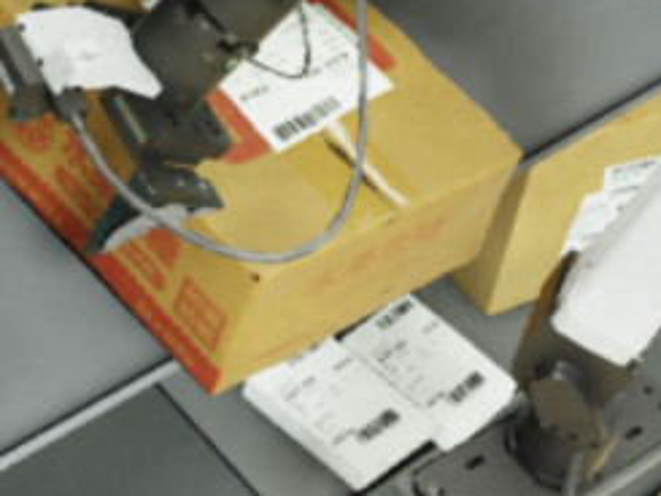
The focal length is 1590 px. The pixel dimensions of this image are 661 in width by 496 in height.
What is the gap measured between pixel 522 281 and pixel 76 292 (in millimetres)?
740

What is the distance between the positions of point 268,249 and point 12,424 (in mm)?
200

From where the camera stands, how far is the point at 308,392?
5.201 ft

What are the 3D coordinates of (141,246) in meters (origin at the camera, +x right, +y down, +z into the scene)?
(-0.124, -0.001, 1.040)

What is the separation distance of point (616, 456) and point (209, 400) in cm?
62.4

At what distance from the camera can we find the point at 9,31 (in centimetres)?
83.8

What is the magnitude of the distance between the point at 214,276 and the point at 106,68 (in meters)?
0.192

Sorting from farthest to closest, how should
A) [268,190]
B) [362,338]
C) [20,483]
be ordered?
1. [362,338]
2. [20,483]
3. [268,190]

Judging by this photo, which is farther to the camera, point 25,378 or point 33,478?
point 33,478

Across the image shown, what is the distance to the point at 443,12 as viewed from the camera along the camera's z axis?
1347mm

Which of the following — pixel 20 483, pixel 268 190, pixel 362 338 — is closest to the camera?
pixel 268 190

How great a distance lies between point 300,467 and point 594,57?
501 mm

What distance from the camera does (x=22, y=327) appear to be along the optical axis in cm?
105.0

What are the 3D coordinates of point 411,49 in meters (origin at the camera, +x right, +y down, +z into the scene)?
(0.056, -0.137, 1.109)

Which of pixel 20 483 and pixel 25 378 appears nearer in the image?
pixel 25 378

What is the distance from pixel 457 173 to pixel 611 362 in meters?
0.179

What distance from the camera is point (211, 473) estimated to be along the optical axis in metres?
1.539

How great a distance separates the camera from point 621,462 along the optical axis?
105.2cm

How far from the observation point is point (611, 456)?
3.420ft

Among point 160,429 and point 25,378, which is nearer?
point 25,378

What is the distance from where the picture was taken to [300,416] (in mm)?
1564

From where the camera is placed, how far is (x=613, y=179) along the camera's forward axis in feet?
5.379

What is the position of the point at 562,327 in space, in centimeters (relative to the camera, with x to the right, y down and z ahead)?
(13.4, 4.6, 92.3)
